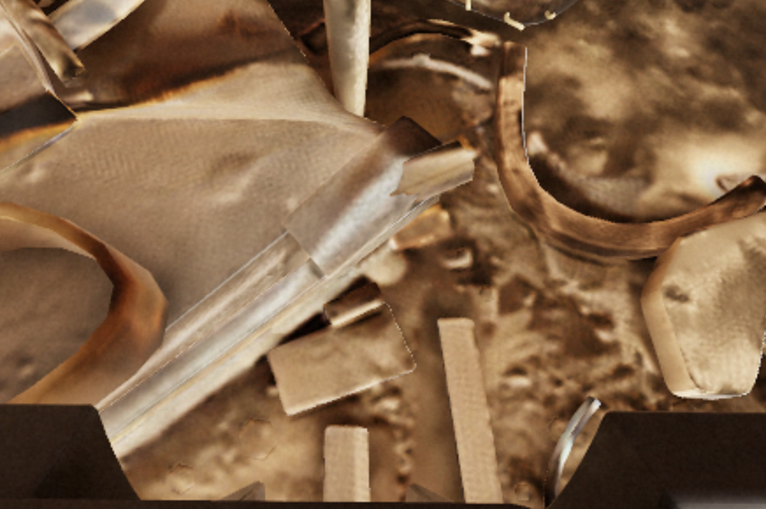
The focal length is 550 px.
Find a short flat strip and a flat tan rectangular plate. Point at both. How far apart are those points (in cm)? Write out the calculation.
Short flat strip: pixel (338, 487), depth ~ 19.1 cm
Flat tan rectangular plate: pixel (339, 351), depth ~ 20.9 cm
Gap across the image ~ 4.4 cm
Depth gap = 20.9 - 19.1 = 1.8 cm
Distance = sqrt(gap across the image**2 + depth gap**2) = sqrt(4.4**2 + 1.8**2) = 4.8 cm
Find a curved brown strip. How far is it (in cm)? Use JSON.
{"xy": [570, 227], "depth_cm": 21.9}
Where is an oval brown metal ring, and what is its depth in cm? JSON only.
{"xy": [125, 329], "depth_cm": 12.5}
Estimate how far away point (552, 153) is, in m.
0.242
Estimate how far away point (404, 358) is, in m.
0.209
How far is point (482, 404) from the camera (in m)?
0.203
